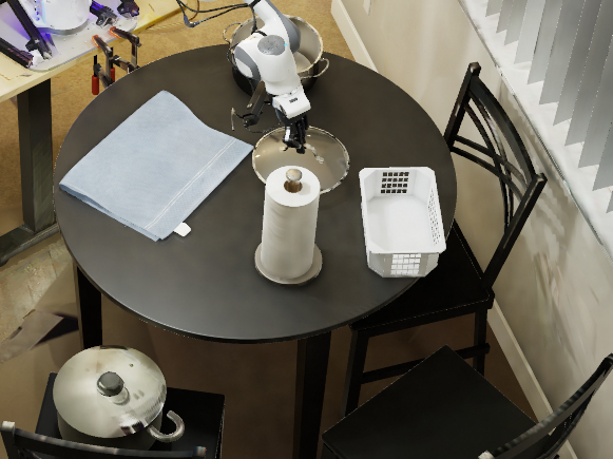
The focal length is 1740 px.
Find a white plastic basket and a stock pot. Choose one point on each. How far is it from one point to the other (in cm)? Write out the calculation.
White plastic basket: pixel (399, 232), depth ≈ 442.2 cm
Stock pot: pixel (92, 398), depth ≈ 419.6 cm
Gap in the image plane ≈ 84.7 cm
Depth gap = 442.2 - 419.6 = 22.6 cm
Straight-line distance = sqrt(gap in the image plane^2 + depth gap^2) = sqrt(84.7^2 + 22.6^2) = 87.7 cm
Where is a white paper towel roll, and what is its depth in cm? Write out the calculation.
Location: (293, 249)
Opposite edges: (263, 220), (316, 224)
Size in pixels = sqrt((316 - 263)^2 + (224 - 220)^2) = 53 px
Physical size ≈ 12.7 cm
Depth = focal length * physical size / size in pixels = 1740 * 12.7 / 53 = 416.9 cm
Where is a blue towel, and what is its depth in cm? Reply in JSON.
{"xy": [131, 182], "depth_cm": 450.8}
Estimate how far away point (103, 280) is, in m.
4.281
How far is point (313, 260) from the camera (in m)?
4.333
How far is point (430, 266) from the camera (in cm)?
432.0
